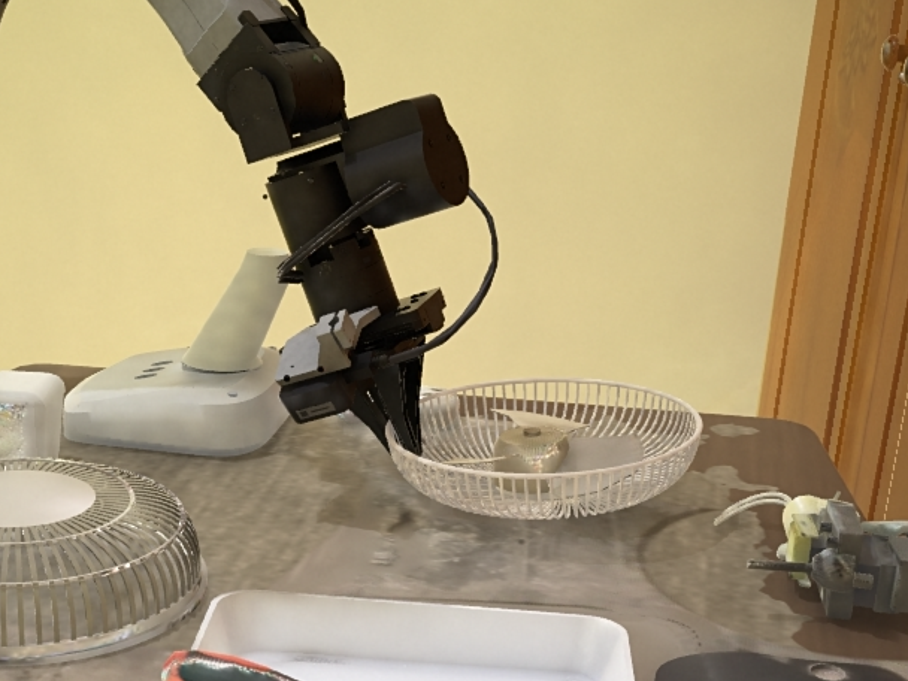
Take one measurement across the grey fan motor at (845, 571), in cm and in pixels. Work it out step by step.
Real span ≈ 5.7 cm
Edges: (830, 618), (862, 522)
Apparent span = √((862 − 830)² + (618 − 522)²) = 101 px
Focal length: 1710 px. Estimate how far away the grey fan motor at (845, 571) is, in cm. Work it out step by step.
Depth = focal length × real span / apparent span = 1710 × 5.7 / 101 = 96.5 cm
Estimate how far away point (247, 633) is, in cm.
89.6
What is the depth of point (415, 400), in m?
1.155
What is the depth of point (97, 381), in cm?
125.0
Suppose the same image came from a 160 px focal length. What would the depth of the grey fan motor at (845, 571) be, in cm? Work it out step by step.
Depth = focal length × real span / apparent span = 160 × 5.7 / 101 = 9.0 cm
